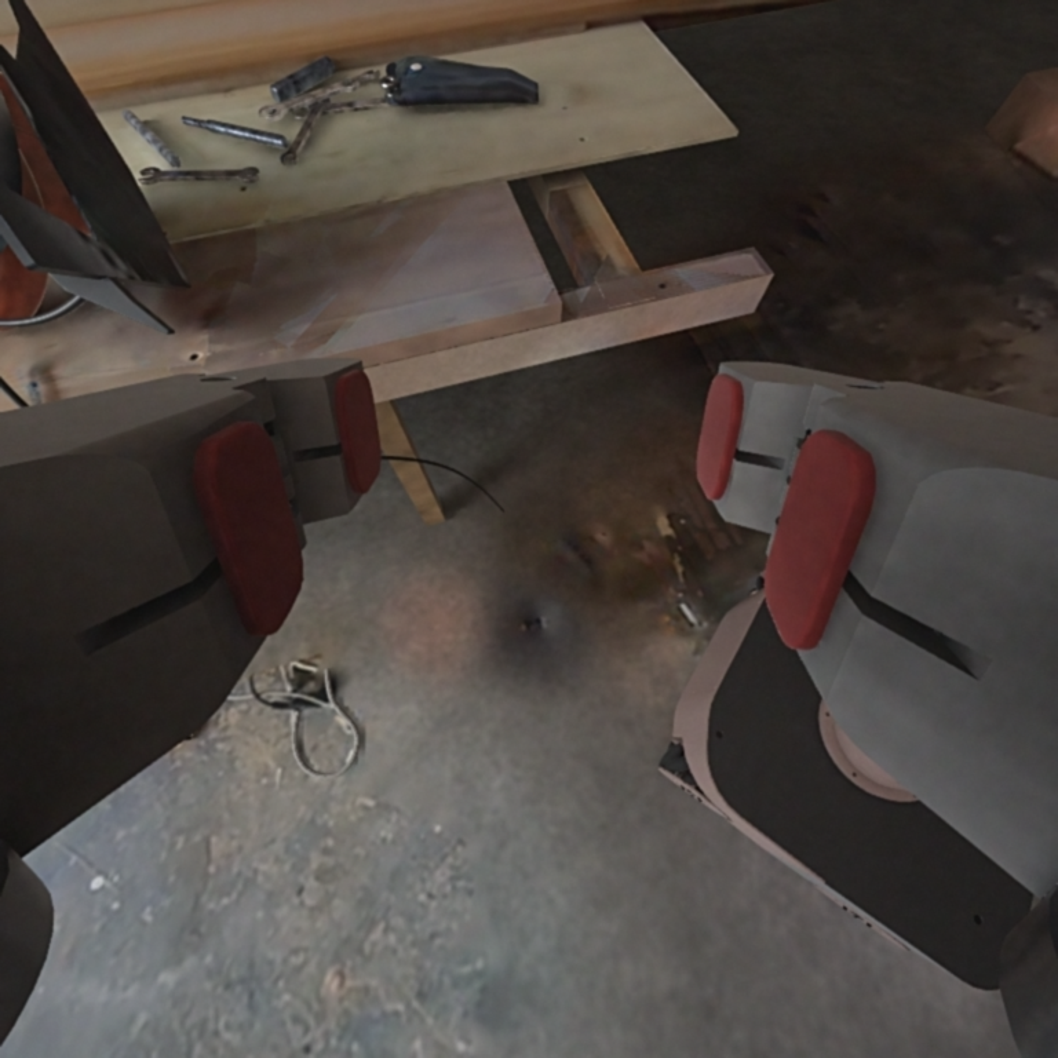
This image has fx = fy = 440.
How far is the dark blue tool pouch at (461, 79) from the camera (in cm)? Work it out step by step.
Real span ≈ 17.7 cm
Opposite edges: (380, 82), (530, 78)
Span in pixels = sqrt((530 - 380)^2 + (82 - 78)^2) = 150 px
Distance from the camera = focal length * real span / span in pixels = 440 * 17.7 / 150 = 51.9 cm
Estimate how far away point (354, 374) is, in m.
0.115
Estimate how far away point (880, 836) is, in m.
0.662
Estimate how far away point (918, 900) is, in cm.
63.2
